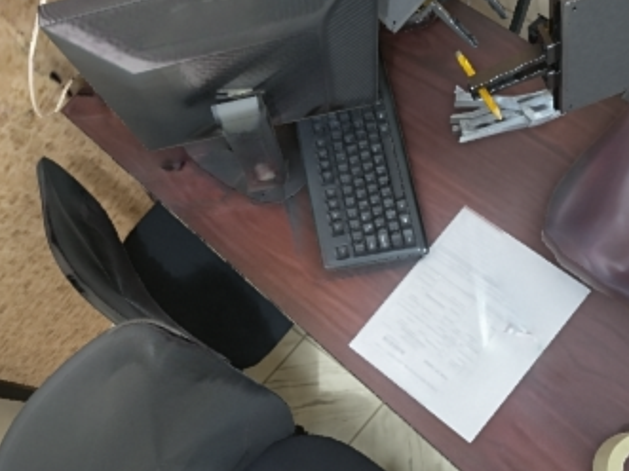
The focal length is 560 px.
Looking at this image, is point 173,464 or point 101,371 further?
point 173,464

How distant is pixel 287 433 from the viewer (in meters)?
1.087

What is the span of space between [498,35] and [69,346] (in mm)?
1304

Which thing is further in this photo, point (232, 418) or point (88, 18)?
point (232, 418)

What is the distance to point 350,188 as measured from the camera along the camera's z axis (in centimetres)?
88.5

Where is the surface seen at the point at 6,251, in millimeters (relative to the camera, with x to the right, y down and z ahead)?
(-651, 39, 1124)

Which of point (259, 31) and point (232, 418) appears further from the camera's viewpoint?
point (232, 418)

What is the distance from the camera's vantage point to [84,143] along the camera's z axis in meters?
1.145

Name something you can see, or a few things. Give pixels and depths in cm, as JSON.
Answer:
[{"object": "white form", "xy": [451, 308], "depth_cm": 83.8}, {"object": "tape roll", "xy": [607, 458], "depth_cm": 71.0}]

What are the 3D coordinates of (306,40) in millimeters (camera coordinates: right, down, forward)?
(-14, -216, 679)

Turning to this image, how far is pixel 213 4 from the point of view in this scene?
0.634 m

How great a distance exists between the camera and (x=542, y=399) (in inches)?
30.81

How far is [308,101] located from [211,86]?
0.141m

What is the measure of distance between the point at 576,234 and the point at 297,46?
45.2 cm

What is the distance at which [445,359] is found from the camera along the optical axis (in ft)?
2.660

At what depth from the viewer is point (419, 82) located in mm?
984

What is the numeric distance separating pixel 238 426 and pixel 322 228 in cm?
40.4

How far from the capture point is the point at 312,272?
0.879 m
